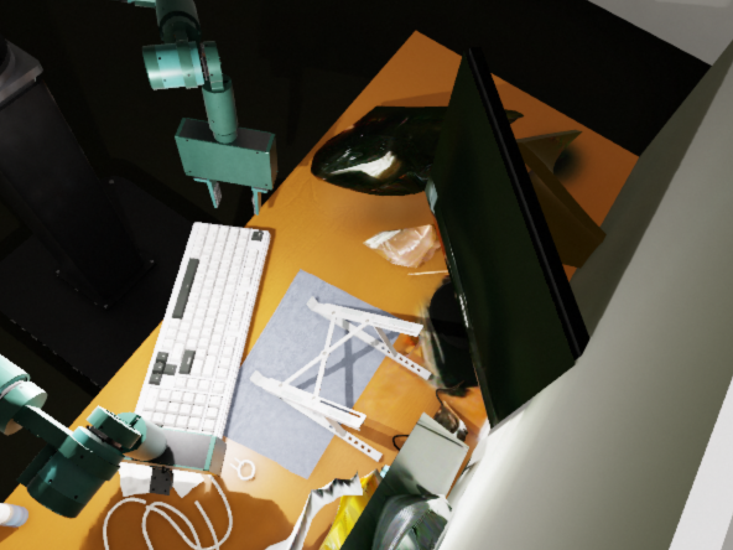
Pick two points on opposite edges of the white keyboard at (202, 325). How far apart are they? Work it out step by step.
True size ≈ 14.8 cm
Endpoints: (164, 317), (246, 336)
Apparent size = √((246 - 164)² + (336 - 317)²) = 84 px
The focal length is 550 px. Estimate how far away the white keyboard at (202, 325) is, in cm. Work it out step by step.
Depth = focal length × true size / apparent size = 550 × 14.8 / 84 = 96.9 cm
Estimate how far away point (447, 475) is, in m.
0.79
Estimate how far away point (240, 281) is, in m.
1.00
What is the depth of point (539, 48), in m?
2.46
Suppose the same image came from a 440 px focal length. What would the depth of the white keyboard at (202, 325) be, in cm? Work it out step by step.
Depth = focal length × true size / apparent size = 440 × 14.8 / 84 = 77.5 cm
